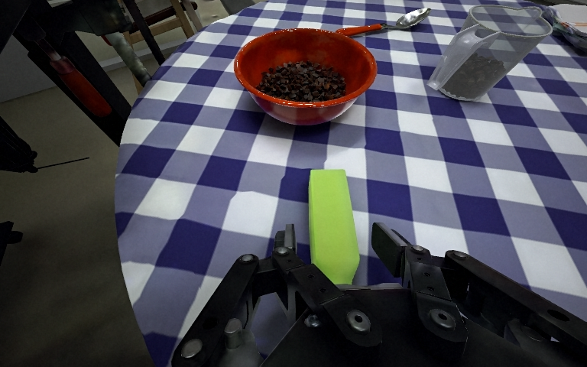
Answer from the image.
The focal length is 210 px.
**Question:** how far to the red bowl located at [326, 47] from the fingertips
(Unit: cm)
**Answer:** Roughly 25.9cm.

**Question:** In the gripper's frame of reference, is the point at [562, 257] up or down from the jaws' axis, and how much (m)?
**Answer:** 0.028m down.

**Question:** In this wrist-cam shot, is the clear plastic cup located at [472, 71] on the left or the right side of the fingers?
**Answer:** Right.

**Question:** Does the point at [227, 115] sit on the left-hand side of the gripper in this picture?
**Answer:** Yes.

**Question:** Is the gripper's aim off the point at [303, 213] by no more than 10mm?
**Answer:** No.

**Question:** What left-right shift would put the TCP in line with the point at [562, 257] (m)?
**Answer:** 0.202m right.

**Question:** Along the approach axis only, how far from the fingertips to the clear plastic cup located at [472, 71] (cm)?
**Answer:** Roughly 12.5cm.

